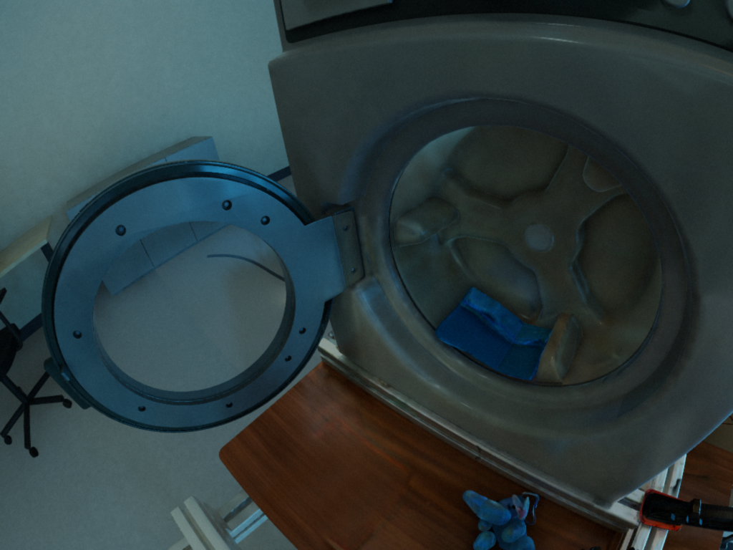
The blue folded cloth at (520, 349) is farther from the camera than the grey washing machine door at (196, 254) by 8.9 centimeters.
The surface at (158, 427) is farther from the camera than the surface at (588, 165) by 8.5 centimeters.
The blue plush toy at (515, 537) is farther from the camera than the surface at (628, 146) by 11.1 centimeters.
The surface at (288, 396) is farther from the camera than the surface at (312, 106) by 21.0 centimeters.
